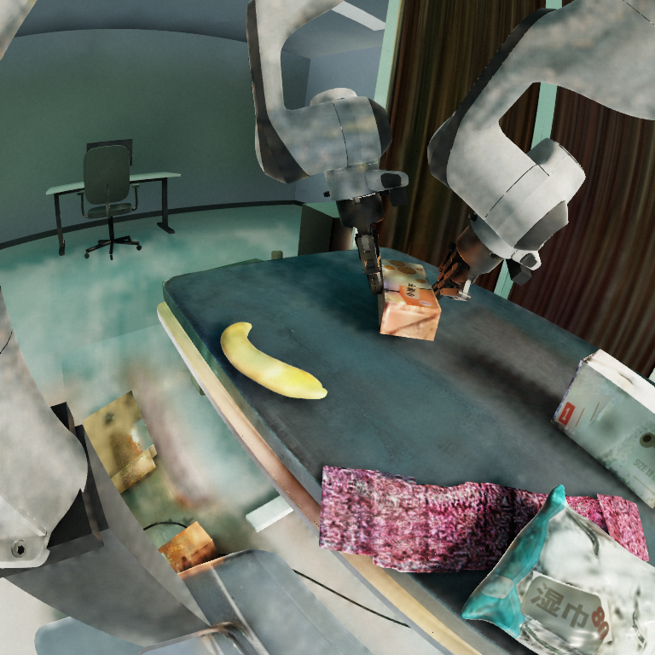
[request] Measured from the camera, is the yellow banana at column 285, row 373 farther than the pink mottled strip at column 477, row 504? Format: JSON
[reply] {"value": true}
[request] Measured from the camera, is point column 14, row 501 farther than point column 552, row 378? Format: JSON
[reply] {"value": false}
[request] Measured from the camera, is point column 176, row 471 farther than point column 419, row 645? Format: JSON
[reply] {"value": true}
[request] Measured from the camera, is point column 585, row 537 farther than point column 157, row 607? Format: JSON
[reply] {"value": false}
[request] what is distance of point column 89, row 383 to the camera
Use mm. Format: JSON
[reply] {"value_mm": 1287}
